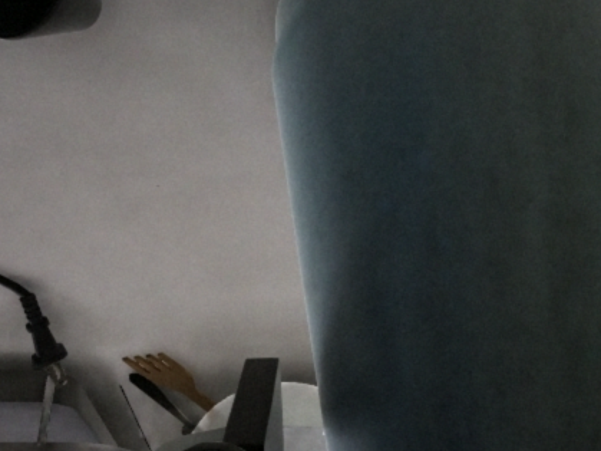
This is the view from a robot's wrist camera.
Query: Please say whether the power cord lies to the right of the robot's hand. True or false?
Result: false
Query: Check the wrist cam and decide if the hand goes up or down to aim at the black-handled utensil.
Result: Looks like down.
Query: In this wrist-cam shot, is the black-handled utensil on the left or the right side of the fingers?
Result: Left, I think.
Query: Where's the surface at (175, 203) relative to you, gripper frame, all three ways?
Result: Move the gripper 9.3 cm to the left, 0.8 cm up and 14.6 cm forward.
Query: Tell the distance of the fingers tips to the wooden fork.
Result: 32.6 cm, roughly.
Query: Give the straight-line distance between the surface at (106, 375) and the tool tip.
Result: The surface at (106, 375) is 35.6 cm away.
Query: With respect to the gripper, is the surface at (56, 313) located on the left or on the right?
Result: Easy: left.
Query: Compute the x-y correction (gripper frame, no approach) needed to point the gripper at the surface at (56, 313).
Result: The sideways and vertical offset from the gripper's axis to the surface at (56, 313) is 17.4 cm to the left and 6.6 cm down.
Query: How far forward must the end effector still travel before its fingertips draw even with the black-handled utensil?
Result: 29.4 cm in the pointing direction.
